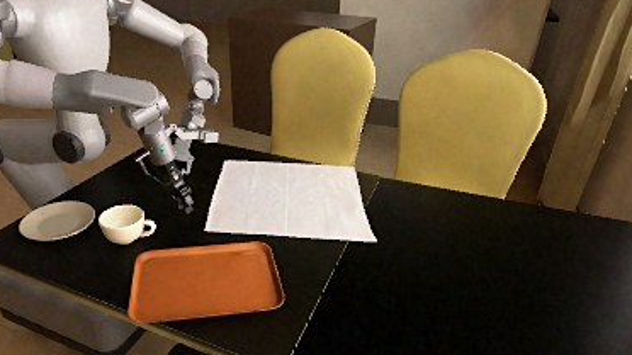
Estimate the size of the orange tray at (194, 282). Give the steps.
Physical span ≈ 30.8 cm
Edges: (131, 288), (278, 275)
Span in the image = √((278 - 131)² + (288 - 275)²) = 148 px
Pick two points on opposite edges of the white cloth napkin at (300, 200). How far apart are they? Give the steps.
Physical span ≈ 41.8 cm
Edges: (212, 195), (361, 204)
Span in the image = √((361 - 212)² + (204 - 195)²) = 149 px
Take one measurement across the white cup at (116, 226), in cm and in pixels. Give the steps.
Physical span ≈ 10.1 cm
Edges: (101, 232), (144, 216)
Span in the image = √((144 - 101)² + (232 - 216)²) = 46 px
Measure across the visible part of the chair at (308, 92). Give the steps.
Physical span ≈ 43.0 cm
Edges: (271, 85), (368, 104)
Span in the image = √((368 - 271)² + (104 - 85)²) = 99 px
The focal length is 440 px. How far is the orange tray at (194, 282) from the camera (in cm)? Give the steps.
Distance = focal length × physical span / span in the image = 440 × 30.8 / 148 = 91.6 cm
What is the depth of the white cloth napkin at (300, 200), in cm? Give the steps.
Distance = focal length × physical span / span in the image = 440 × 41.8 / 149 = 123.4 cm
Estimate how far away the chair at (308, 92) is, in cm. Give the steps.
Distance = focal length × physical span / span in the image = 440 × 43.0 / 99 = 191.1 cm
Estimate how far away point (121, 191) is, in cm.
128.6
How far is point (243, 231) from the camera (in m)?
1.108
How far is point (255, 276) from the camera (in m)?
0.964
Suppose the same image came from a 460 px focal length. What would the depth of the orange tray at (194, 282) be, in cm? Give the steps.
Distance = focal length × physical span / span in the image = 460 × 30.8 / 148 = 95.7 cm
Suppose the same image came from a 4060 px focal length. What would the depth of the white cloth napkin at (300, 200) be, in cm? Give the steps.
Distance = focal length × physical span / span in the image = 4060 × 41.8 / 149 = 1139.0 cm
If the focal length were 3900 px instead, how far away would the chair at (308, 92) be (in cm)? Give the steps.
Distance = focal length × physical span / span in the image = 3900 × 43.0 / 99 = 1693.9 cm
